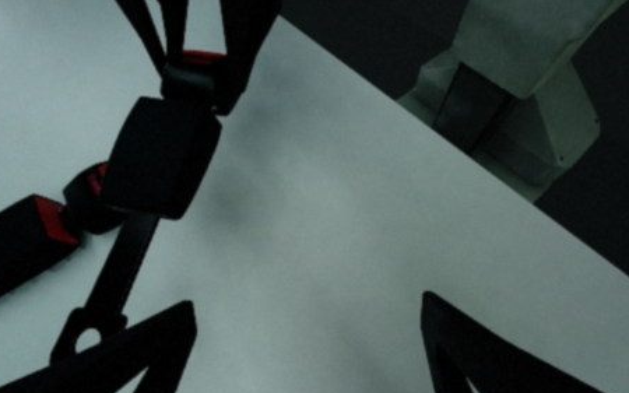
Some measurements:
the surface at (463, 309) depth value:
210 millimeters
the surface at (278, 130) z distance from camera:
290 millimeters
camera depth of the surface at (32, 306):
243 millimeters
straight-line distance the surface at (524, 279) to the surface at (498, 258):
22 millimeters
